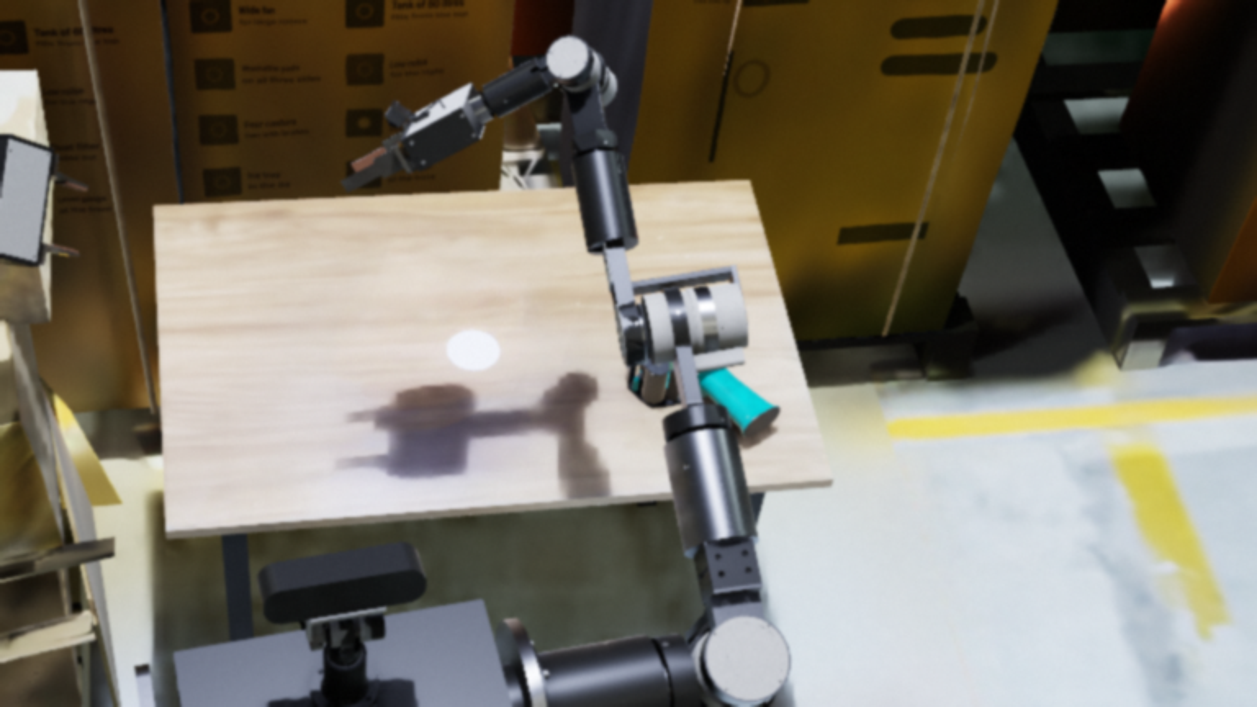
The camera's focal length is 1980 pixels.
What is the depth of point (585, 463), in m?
2.751
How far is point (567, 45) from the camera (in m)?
2.340
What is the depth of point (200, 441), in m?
2.706
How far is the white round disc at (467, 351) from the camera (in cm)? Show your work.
Real size: about 7.5 cm
Endpoints: (447, 351), (499, 351)
Apparent size = 499 - 447 = 52 px
Distance from the camera = focal length * real size / apparent size = 1980 * 7.5 / 52 = 285.6 cm
